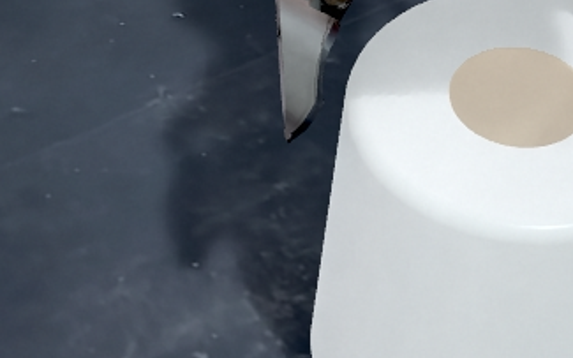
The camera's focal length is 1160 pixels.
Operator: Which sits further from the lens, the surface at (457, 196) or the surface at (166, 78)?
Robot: the surface at (166, 78)
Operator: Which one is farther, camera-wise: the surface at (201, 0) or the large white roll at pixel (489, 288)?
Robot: the surface at (201, 0)
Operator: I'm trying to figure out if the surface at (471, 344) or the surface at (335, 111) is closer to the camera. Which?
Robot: the surface at (471, 344)
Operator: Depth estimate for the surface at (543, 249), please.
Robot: 327 mm
